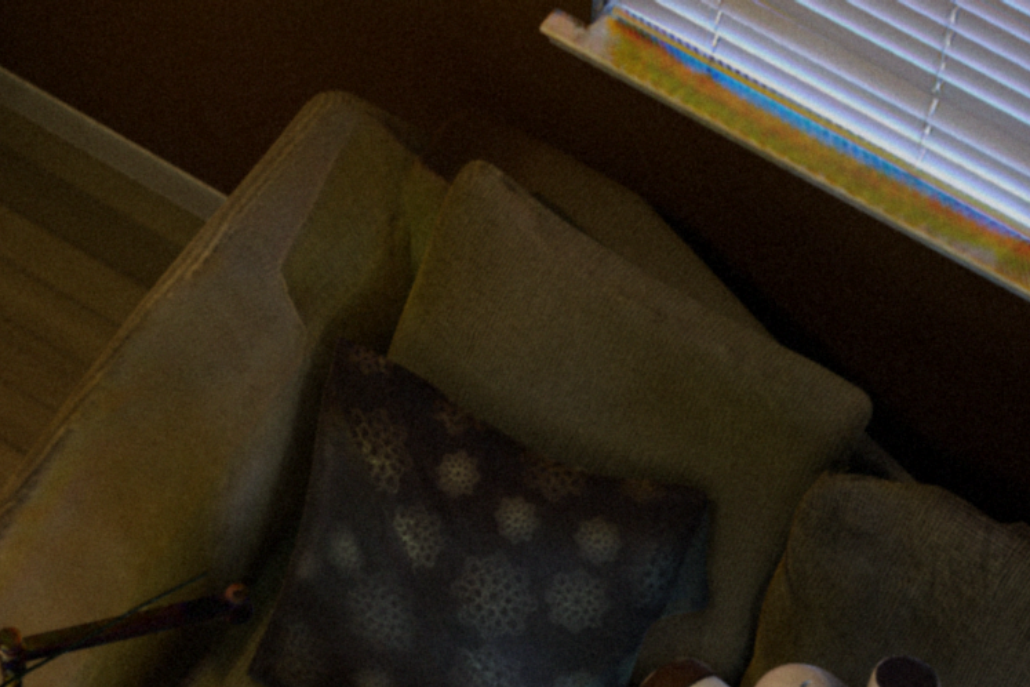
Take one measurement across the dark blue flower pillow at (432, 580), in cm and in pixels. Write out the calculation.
Physical span ≈ 44.5 cm
Edges: (300, 524), (634, 666)
Span in pixels = sqrt((634 - 300)^2 + (666 - 524)^2) = 363 px
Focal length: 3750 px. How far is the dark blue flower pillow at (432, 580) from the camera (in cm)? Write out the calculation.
Depth = focal length * physical span / span in pixels = 3750 * 44.5 / 363 = 459.7 cm
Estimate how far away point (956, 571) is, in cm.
436.1
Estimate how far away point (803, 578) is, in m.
4.400
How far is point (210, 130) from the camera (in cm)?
537.6
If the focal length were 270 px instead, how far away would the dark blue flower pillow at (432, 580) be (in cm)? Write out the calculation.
Depth = focal length * physical span / span in pixels = 270 * 44.5 / 363 = 33.1 cm
